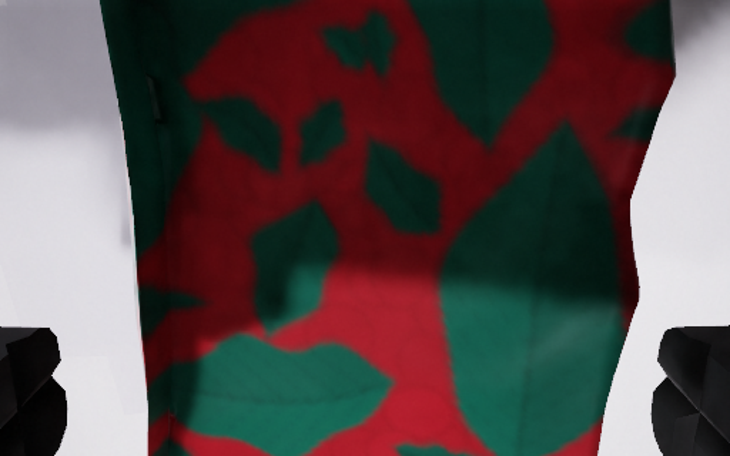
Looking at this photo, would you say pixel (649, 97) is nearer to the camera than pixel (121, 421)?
yes
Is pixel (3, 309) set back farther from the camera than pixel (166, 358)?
yes
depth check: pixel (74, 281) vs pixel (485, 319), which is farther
Pixel (74, 281) is the more distant one.
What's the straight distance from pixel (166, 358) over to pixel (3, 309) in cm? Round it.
I'd say 12 centimeters.
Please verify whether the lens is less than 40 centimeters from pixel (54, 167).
yes
